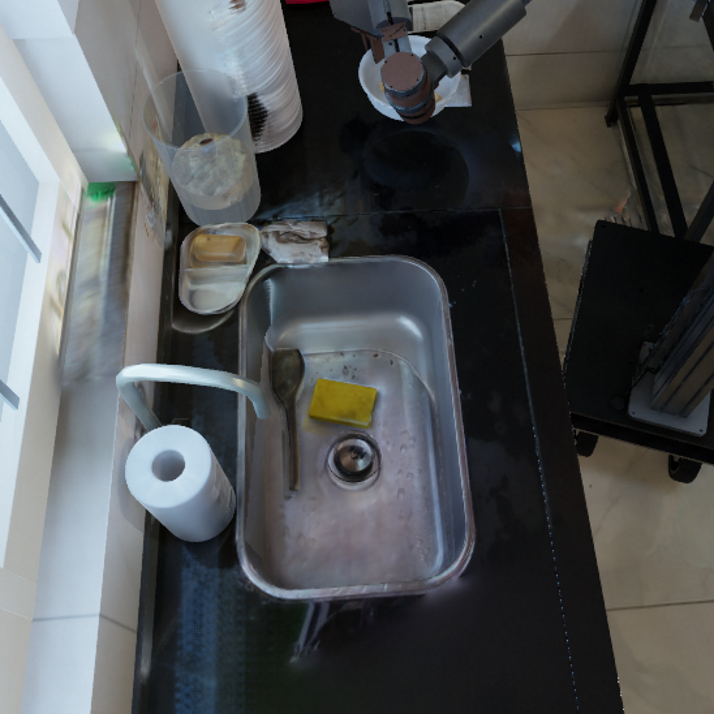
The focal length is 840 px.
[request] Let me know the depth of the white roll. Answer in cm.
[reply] 107 centimetres
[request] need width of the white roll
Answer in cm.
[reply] 11 centimetres
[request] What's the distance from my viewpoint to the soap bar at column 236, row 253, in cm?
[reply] 141 centimetres
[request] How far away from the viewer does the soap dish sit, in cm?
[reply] 141 centimetres
